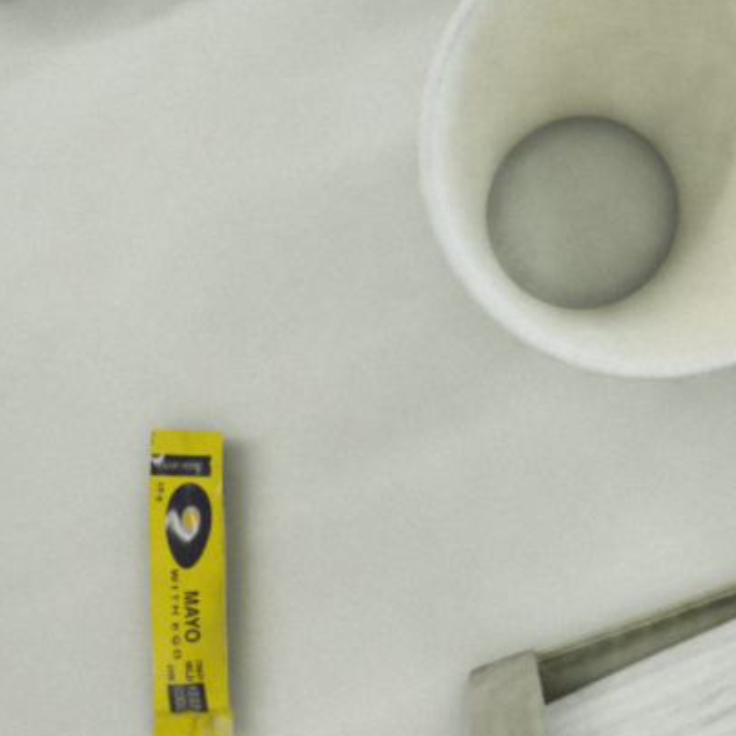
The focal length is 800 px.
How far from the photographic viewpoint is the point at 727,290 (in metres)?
0.181

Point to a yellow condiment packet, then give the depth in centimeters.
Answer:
(199, 516), 26.8 centimeters

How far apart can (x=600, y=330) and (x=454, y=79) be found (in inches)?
2.87

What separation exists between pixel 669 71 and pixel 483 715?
0.187 meters

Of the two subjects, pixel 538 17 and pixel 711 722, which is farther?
pixel 711 722

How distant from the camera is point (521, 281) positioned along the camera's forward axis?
24.9cm

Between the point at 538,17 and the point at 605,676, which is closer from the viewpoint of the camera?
the point at 538,17

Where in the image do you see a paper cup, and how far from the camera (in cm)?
[700, 194], 22.4 cm

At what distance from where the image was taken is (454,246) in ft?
0.493

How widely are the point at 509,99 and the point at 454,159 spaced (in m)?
0.041

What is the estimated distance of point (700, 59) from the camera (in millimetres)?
188

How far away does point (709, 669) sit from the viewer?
0.229 m

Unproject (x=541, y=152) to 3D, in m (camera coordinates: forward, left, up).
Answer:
(0.247, -0.054, 0.067)

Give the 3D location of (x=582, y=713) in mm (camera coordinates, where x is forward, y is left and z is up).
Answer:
(242, -67, -108)

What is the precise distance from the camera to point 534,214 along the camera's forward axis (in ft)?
0.813

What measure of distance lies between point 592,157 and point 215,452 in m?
0.153

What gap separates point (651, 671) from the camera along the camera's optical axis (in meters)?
0.244

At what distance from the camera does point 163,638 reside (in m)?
0.272

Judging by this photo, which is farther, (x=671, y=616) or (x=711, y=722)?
(x=671, y=616)
